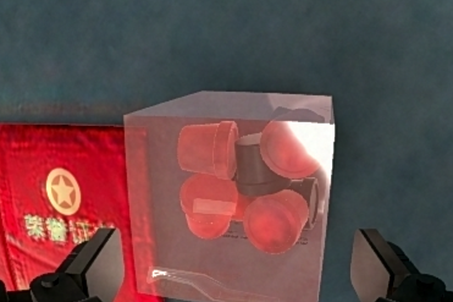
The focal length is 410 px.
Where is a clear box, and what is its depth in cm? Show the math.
Pixel: (222, 157)
Opposite edges: (128, 194), (328, 206)
Size in pixels = √((328 − 128)² + (206 − 194)²) = 200 px
True size ≈ 8.2 cm
Depth = focal length × true size ÷ size in pixels = 410 × 8.2 ÷ 200 = 16.8 cm
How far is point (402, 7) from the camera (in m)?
0.22
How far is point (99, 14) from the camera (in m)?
0.26
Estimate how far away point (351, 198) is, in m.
0.26
